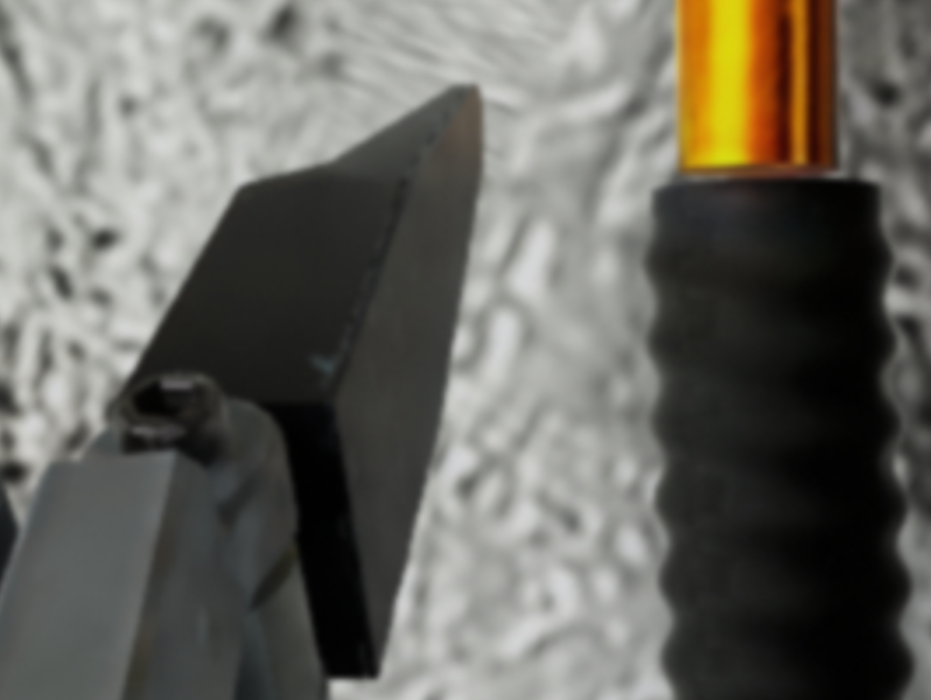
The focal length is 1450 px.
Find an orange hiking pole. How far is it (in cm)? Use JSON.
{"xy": [729, 425], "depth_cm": 15.6}
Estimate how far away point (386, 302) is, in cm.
9.0
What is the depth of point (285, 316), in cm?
8.4
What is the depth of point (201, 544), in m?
0.06
